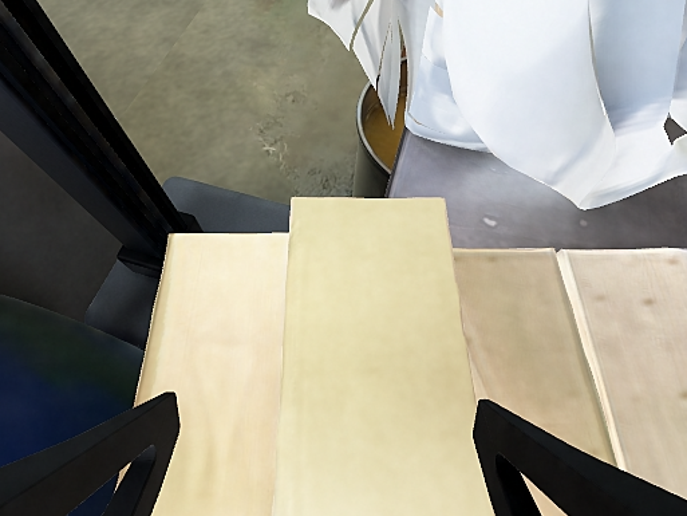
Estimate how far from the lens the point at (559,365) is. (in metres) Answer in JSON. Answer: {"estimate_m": 0.193}
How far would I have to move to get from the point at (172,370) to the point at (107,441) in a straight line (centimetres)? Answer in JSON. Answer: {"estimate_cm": 11.8}
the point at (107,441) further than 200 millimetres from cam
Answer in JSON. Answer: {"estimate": false}
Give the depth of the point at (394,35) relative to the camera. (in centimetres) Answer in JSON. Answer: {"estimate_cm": 34.7}
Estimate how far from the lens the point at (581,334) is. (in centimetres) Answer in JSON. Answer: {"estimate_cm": 20.4}
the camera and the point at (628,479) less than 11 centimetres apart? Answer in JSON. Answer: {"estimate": true}
